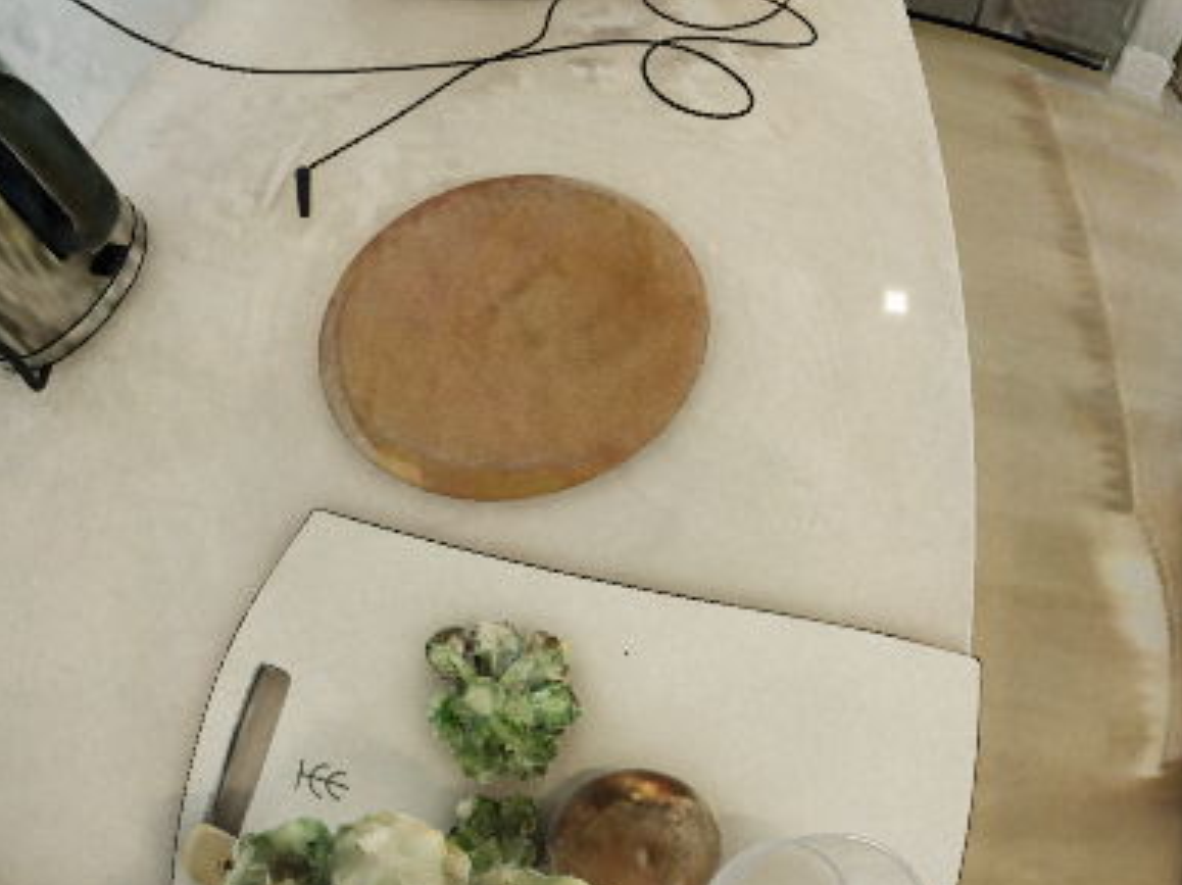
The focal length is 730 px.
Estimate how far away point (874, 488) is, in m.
0.283
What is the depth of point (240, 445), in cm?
33.7
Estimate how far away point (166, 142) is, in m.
0.456
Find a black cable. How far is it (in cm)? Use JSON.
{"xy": [304, 176], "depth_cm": 39.4}
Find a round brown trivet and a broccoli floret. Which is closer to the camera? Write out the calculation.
Round brown trivet: pixel (568, 298), depth ~ 33.6 cm
Broccoli floret: pixel (519, 699), depth ~ 23.7 cm
Compare the depths: 23.7 < 33.6
Closer to the camera: broccoli floret
